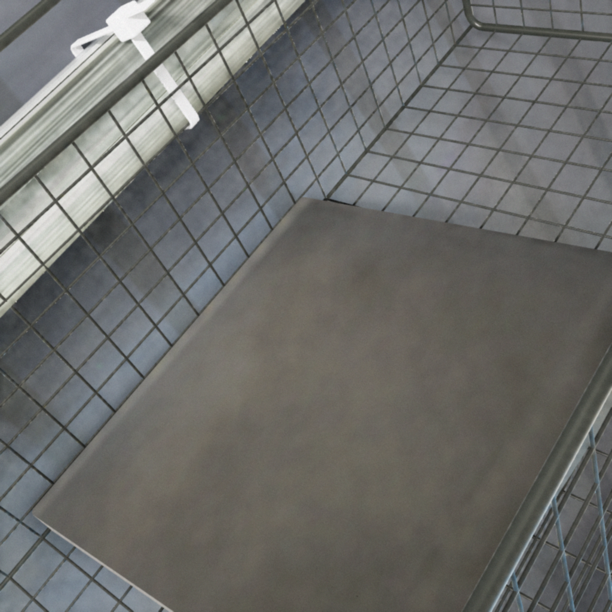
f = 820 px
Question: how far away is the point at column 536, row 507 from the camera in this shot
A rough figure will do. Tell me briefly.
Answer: Close to 12 cm.

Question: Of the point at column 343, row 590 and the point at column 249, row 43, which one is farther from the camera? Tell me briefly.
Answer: The point at column 249, row 43, by depth.

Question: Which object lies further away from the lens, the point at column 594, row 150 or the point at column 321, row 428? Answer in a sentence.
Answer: The point at column 594, row 150, it's more distant.

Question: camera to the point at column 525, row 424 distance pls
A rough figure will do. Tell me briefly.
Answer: 20 cm or so.

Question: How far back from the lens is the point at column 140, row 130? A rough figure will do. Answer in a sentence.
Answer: I'd estimate 22 cm.

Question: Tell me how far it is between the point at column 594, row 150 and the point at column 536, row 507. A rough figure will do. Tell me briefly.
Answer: Roughly 34 cm.

